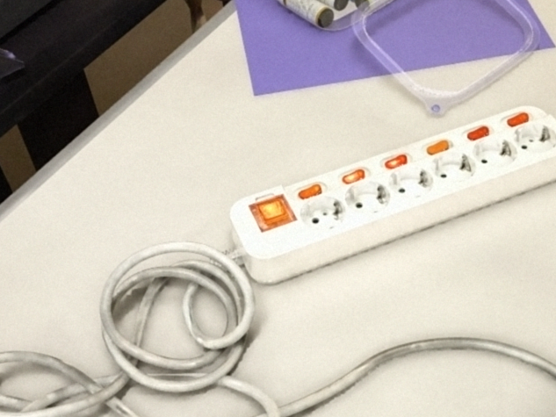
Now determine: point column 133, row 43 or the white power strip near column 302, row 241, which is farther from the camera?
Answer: point column 133, row 43
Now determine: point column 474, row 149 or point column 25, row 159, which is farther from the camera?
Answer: point column 25, row 159
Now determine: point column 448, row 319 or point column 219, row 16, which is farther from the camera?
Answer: point column 219, row 16
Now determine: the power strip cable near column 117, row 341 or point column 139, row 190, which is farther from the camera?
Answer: point column 139, row 190
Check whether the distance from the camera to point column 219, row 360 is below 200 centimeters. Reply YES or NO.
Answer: YES
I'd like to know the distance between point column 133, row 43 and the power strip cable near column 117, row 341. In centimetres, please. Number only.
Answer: 163.6
